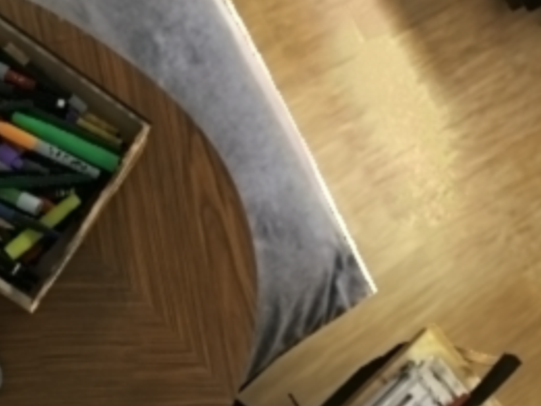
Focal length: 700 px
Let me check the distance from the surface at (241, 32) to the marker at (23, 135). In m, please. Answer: approximately 0.790 metres
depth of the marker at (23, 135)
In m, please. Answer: approximately 0.621 metres
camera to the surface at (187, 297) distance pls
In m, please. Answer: approximately 0.732 metres
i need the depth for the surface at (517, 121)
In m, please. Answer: approximately 2.108 metres
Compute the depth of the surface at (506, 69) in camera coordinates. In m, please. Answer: approximately 2.106 metres
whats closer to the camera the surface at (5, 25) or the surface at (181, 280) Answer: the surface at (5, 25)
